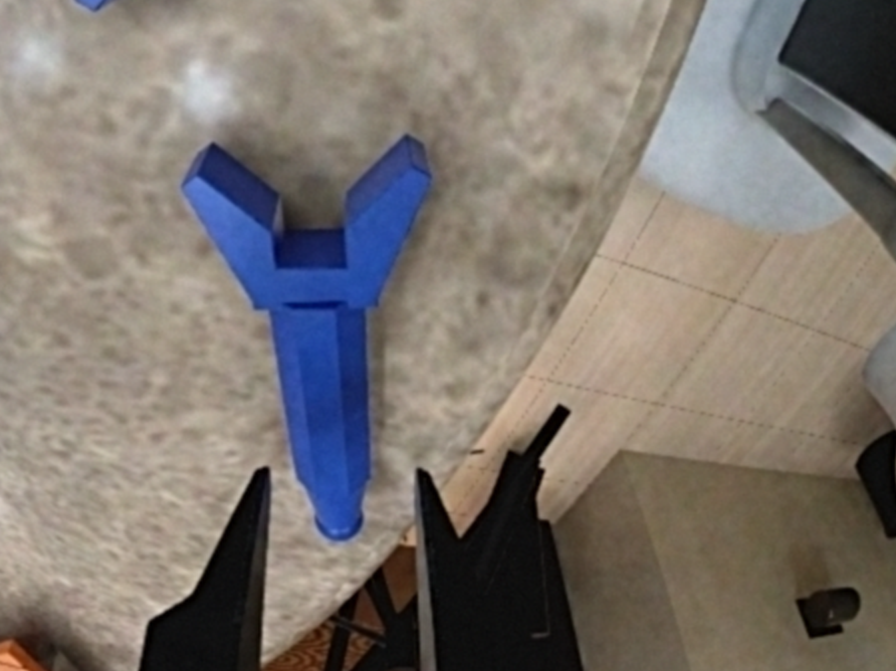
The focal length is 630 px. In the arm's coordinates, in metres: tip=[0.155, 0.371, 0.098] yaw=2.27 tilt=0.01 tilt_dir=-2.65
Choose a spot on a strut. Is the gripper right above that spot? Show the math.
Strut: pixel (303, 313)
Going straight down, the gripper lands at: (343, 436)
Error right in the picture ≈ -0.007 m
Error up in the picture ≈ 0.029 m
Picture right, in the arm's axes = (cos(yaw), sin(yaw)) = (cos(2.27), sin(2.27)) = (-0.644, 0.765)
Picture up, in the arm's axes = (-sin(yaw), cos(yaw)) = (-0.765, -0.644)
Move = error right × picture right + error up × picture up = -0.007 × (-0.644, 0.765) + 0.029 × (-0.765, -0.644) = (-0.018, -0.024) m
New position = tip + move = (0.155, 0.371) + (-0.018, -0.024) = (0.137, 0.347) m
Distance to move = √((-0.018)² + (-0.024)²) = 0.030 m
Lined up (within 0.02 m)? 0.030 ≥ 0.02, so no
